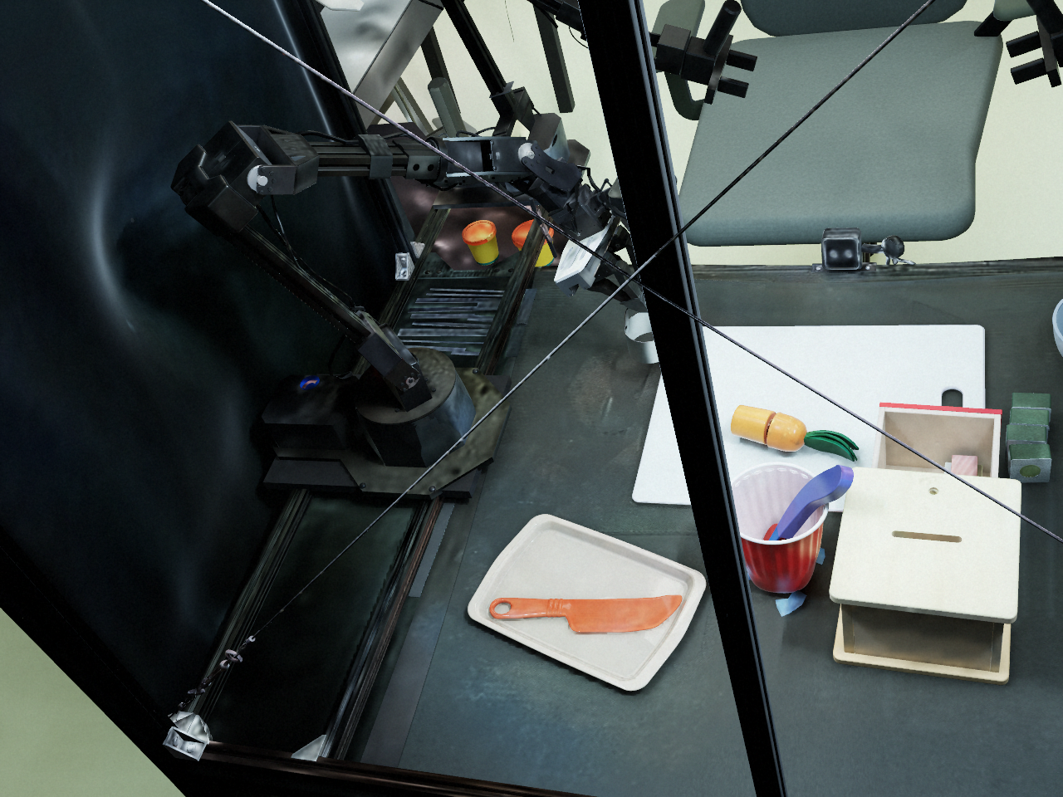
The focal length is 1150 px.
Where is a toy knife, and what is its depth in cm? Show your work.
Location: (631, 619)
Endpoints: (492, 616), (673, 613)
Size in the image = sqrt((673 - 492)^2 + (616 - 613)^2) = 181 px
Real size: about 18.8 cm
Depth = focal length * real size / size in the image = 1150 * 18.8 / 181 = 119.4 cm
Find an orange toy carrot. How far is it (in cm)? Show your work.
Location: (794, 431)
Endpoints: (769, 428), (852, 450)
Size in the image = sqrt((852 - 769)^2 + (450 - 428)^2) = 86 px
Real size: about 8.9 cm
Depth = focal length * real size / size in the image = 1150 * 8.9 / 86 = 119.0 cm
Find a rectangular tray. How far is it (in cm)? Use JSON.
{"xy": [581, 554], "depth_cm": 122.9}
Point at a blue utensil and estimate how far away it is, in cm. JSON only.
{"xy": [838, 480], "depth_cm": 102.2}
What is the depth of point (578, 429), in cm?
136.1
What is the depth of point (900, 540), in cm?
102.1
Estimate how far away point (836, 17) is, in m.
2.164
